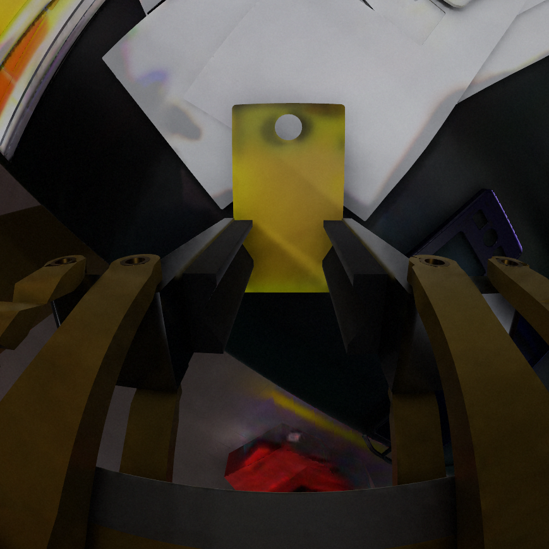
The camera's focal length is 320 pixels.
Break down the path from the hand to the backing sheet at (35,2) into its three gripper-frame parts. Measure in cm. Answer: 16.7 centimeters left, then 16.3 centimeters up, then 3.1 centimeters forward.
